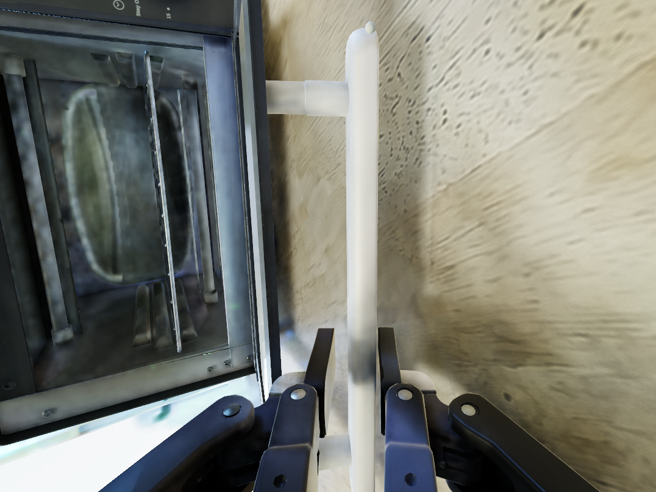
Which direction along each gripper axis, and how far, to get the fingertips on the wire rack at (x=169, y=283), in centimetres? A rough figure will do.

18 centimetres left, then 4 centimetres down, then 15 centimetres forward

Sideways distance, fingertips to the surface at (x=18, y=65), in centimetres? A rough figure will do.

27 centimetres left

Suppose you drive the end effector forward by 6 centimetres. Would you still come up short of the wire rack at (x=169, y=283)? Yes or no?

yes

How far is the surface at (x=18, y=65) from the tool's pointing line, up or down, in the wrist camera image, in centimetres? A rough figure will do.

15 centimetres up

